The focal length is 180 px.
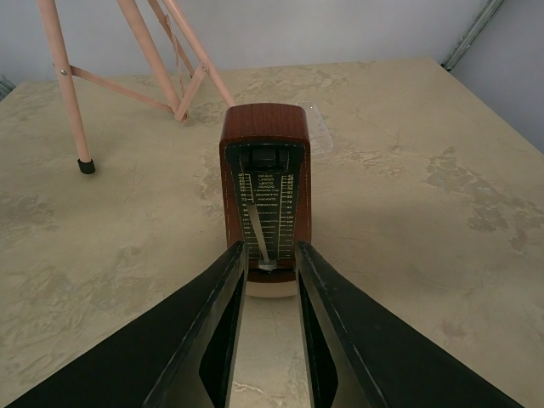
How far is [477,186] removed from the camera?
11.81 inches

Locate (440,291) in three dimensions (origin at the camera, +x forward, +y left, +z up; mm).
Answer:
(223, -207, -108)

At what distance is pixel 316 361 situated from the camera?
6.6 centimetres

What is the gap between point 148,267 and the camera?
0.24 m

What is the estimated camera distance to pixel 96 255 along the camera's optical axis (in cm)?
24.6

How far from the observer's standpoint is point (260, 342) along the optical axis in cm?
19.9

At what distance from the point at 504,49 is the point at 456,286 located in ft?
1.97

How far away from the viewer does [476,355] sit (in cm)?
19.3

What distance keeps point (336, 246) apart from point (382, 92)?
41.1 centimetres

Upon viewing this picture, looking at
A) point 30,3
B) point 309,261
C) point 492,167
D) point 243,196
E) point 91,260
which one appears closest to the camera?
point 309,261

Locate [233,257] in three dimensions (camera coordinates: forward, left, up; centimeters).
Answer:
(7.3, 1.5, -2.1)

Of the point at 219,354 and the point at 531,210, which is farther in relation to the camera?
the point at 531,210

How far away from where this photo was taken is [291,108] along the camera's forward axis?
0.269ft

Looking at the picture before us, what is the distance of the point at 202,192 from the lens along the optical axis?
0.970ft

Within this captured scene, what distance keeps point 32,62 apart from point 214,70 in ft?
1.87

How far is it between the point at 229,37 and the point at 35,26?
40.4cm

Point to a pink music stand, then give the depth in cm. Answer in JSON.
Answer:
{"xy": [125, 6], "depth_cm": 20.6}

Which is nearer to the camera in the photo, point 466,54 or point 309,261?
point 309,261
